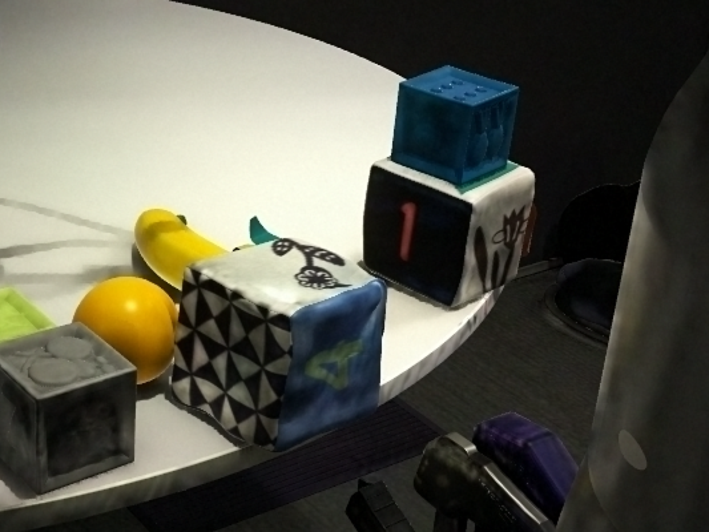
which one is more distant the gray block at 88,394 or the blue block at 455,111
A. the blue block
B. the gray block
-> A
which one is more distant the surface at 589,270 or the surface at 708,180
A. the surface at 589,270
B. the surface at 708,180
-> A
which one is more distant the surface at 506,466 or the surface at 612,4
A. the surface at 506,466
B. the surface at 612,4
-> B
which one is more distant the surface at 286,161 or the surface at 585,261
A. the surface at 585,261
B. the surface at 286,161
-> A
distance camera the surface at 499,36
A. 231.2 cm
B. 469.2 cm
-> A
